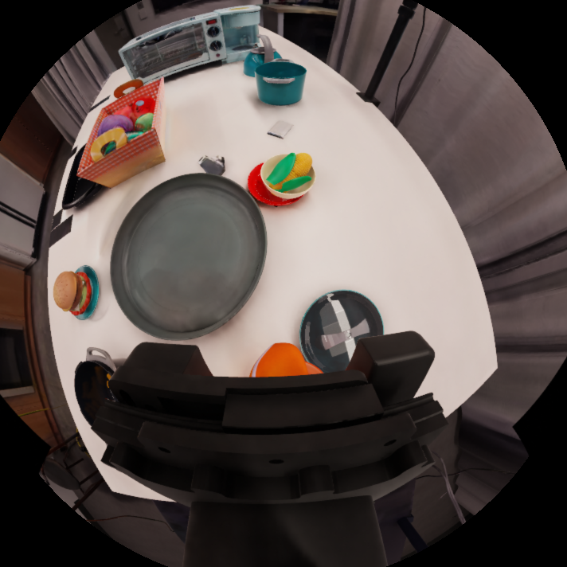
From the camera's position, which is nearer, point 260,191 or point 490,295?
point 260,191

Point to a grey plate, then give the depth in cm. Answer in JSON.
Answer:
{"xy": [182, 279], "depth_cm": 28.2}

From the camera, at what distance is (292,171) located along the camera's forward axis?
0.269m

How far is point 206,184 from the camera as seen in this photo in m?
0.297

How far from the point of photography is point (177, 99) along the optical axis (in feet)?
1.226

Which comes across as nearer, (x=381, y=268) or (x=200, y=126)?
(x=381, y=268)

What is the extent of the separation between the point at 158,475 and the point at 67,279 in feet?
1.249

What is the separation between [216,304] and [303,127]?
376 millimetres

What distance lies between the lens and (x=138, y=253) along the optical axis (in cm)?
28.6

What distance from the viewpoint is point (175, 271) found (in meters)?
0.283

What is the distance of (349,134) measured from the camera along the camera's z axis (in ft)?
1.155

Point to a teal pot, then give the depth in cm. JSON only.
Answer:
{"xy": [275, 80], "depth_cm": 28.4}

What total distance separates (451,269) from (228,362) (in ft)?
1.331

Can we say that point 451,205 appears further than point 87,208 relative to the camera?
Yes

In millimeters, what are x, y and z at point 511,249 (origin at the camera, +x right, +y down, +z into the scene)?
(900, -123, 482)

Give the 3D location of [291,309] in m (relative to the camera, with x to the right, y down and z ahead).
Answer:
(0.011, 0.035, 0.287)

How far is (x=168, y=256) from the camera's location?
28.7cm

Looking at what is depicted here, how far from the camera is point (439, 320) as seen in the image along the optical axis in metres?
0.289

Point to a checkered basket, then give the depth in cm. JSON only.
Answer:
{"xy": [132, 158], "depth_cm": 27.1}

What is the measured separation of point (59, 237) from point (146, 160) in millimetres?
303

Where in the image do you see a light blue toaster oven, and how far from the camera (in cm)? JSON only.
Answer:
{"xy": [181, 56], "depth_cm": 32.2}
